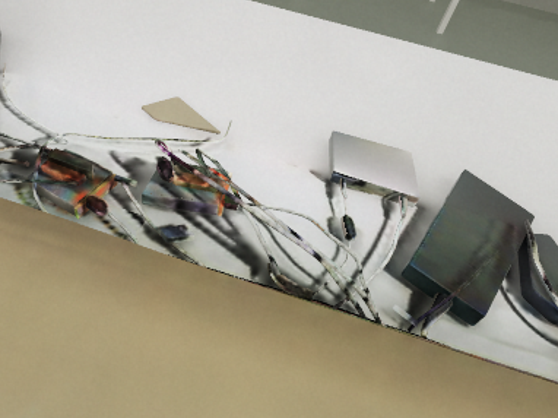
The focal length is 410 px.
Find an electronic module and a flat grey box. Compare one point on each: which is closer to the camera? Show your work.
Electronic module: at (63, 164), depth ≈ 46.8 cm
Flat grey box: at (358, 168), depth ≈ 56.0 cm
Compare the depths: 46.8 < 56.0
Closer: electronic module
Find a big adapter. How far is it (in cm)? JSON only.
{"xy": [474, 227], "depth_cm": 50.5}
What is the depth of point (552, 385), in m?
0.370
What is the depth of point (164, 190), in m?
0.478
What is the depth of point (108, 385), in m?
0.323
